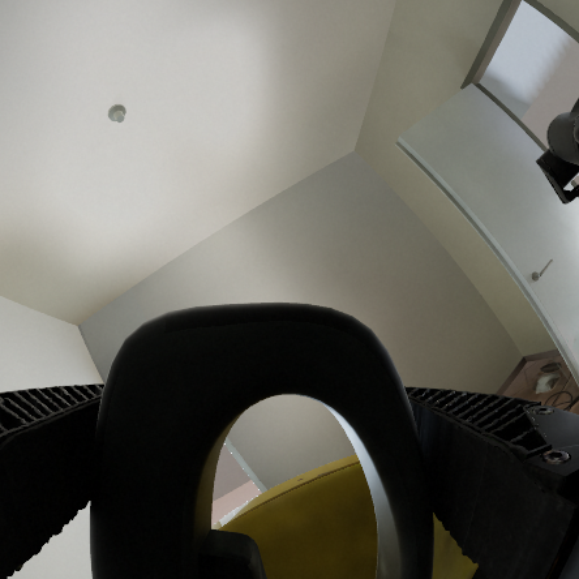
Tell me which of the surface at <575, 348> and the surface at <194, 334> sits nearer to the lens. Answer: The surface at <194, 334>
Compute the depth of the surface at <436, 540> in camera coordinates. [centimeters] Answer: Around 13.2 centimetres
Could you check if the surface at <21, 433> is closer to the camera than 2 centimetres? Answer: No
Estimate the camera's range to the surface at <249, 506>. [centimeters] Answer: Around 14.5 centimetres
